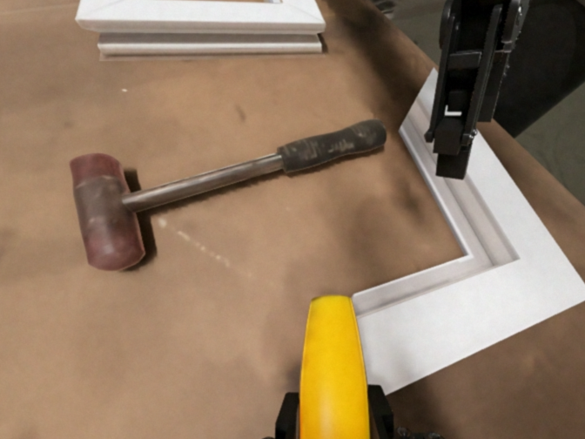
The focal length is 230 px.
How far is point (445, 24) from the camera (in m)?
0.09
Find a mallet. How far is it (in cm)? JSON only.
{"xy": [103, 239], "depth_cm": 15.3}
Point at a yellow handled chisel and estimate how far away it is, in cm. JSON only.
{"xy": [334, 428], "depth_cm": 9.0}
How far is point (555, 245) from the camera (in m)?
0.19
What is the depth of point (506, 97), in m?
0.32
